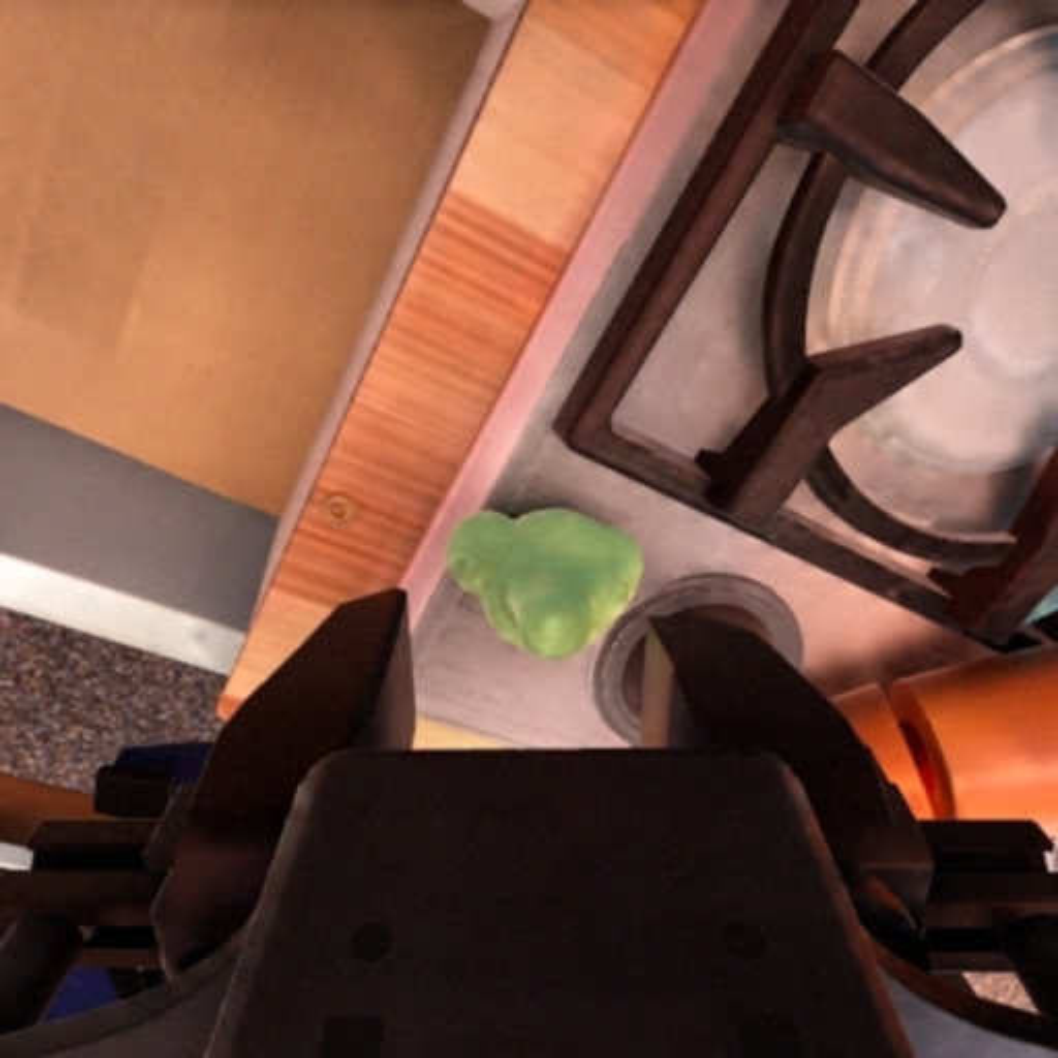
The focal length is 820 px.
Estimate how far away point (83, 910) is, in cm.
7.3
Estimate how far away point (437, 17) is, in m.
0.197
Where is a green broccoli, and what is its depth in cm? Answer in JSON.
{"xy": [530, 575], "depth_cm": 13.6}
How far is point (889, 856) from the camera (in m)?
0.066
